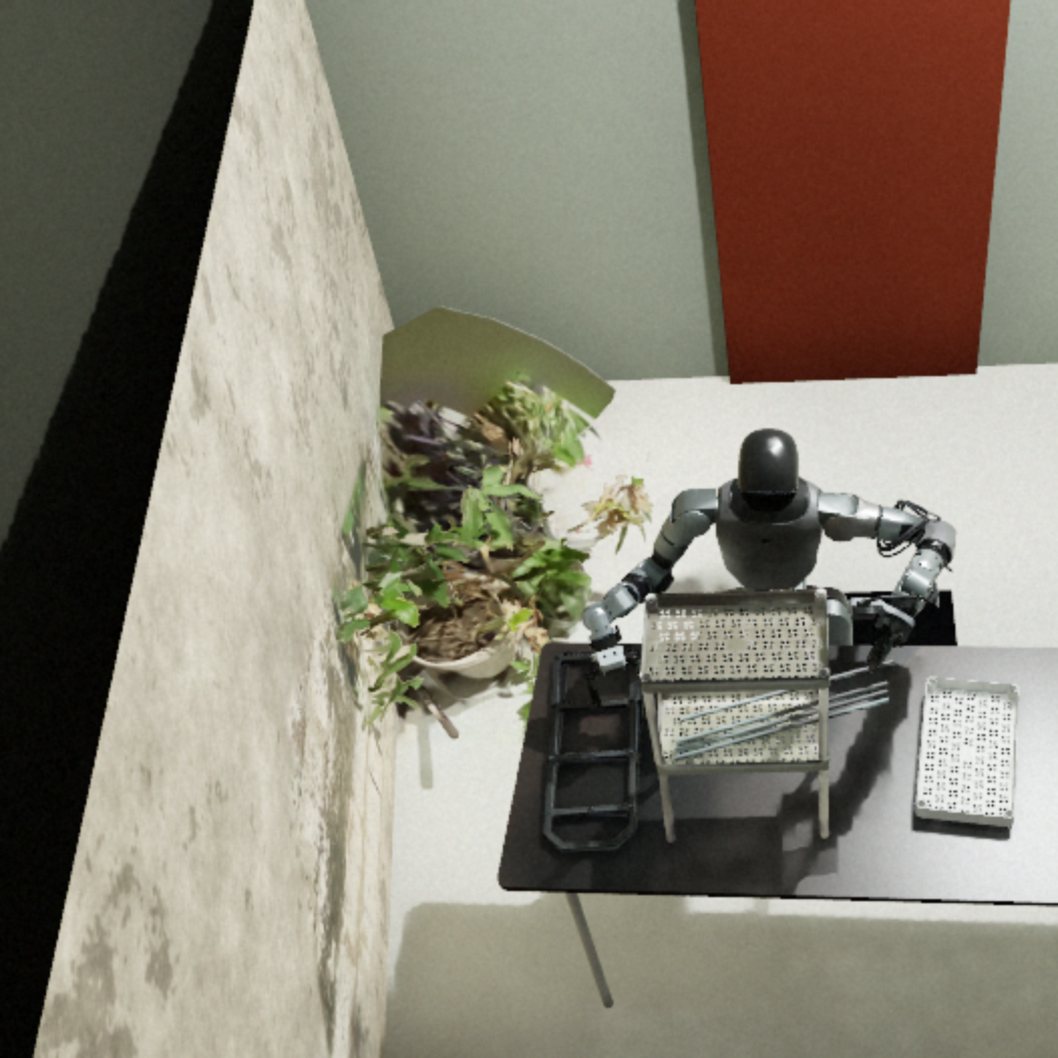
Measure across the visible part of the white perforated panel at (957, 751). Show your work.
Actual size ≈ 18.2 cm
Opposite edges: (921, 748), (1017, 756)
Apparent size = √((1017 − 921)² + (756 − 748)²) = 96 px
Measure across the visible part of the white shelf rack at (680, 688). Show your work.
Actual size ≈ 29.7 cm
Opposite edges: (648, 718), (828, 713)
Apparent size = √((828 − 648)² + (718 − 713)²) = 180 px
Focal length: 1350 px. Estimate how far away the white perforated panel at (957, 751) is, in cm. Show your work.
Depth = focal length × actual size ÷ apparent size = 1350 × 18.2 ÷ 96 = 255.9 cm
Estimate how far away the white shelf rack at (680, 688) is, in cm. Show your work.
Depth = focal length × actual size ÷ apparent size = 1350 × 29.7 ÷ 180 = 222.8 cm
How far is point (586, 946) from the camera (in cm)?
285.2
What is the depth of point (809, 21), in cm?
349.0
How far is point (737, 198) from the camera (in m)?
3.908
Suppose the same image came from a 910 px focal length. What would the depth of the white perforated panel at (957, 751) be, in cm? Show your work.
Depth = focal length × actual size ÷ apparent size = 910 × 18.2 ÷ 96 = 172.5 cm
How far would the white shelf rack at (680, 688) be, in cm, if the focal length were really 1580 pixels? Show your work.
Depth = focal length × actual size ÷ apparent size = 1580 × 29.7 ÷ 180 = 260.7 cm
